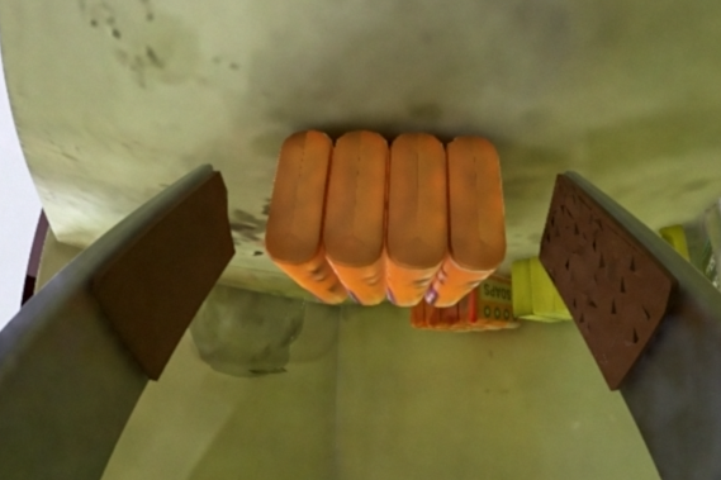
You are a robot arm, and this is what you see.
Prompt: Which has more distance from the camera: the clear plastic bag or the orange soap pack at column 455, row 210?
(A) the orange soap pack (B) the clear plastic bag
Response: (B) the clear plastic bag

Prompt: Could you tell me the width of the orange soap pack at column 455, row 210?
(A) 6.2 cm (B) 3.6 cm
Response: (A) 6.2 cm

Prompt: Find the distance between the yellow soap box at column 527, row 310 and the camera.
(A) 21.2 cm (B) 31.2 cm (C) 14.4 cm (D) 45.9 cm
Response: (A) 21.2 cm

